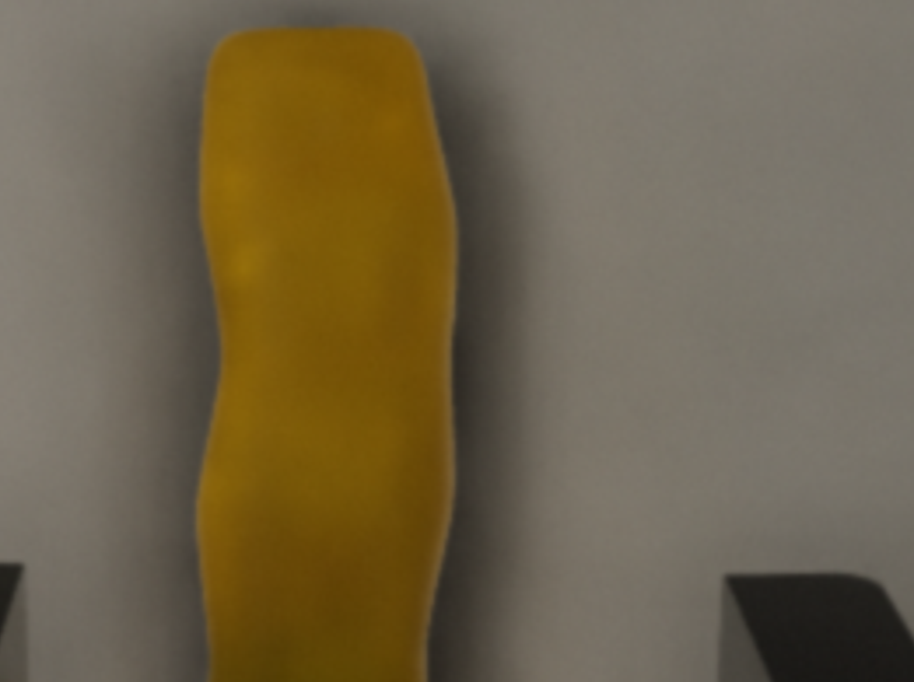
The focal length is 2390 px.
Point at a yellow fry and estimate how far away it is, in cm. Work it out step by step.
Position in the image: (313, 124)
Edge pixels: (210, 437), (451, 437)
Size in the image = 451 - 210 = 241 px
Physical size ≈ 1.3 cm
Distance from the camera = focal length · physical size / size in the image = 2390 · 1.3 / 241 = 12.9 cm
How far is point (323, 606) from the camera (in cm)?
12.9
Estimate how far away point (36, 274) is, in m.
0.144
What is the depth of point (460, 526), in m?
0.142
